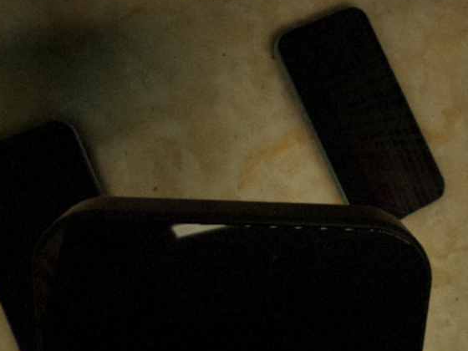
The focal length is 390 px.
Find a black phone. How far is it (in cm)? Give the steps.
Pixel: (378, 144)
Opposite edges: (313, 20), (406, 217)
Apparent size = √((406 - 313)² + (217 - 20)²) = 218 px
True size ≈ 14.7 cm
Depth = focal length × true size / apparent size = 390 × 14.7 / 218 = 26.3 cm
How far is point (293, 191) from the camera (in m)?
0.261
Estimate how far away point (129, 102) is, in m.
0.254
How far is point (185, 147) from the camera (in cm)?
25.5
